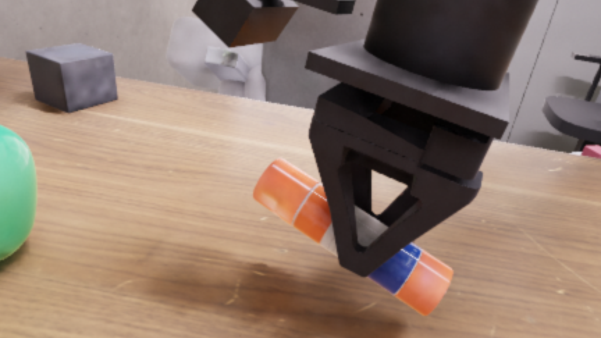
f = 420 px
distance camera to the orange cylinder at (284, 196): 20.8 centimeters.
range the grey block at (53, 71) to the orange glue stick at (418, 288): 37.8 centimeters.
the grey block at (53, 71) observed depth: 39.5 centimeters.
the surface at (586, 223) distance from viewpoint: 32.5 centimeters.
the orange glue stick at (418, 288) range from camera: 19.2 centimeters.
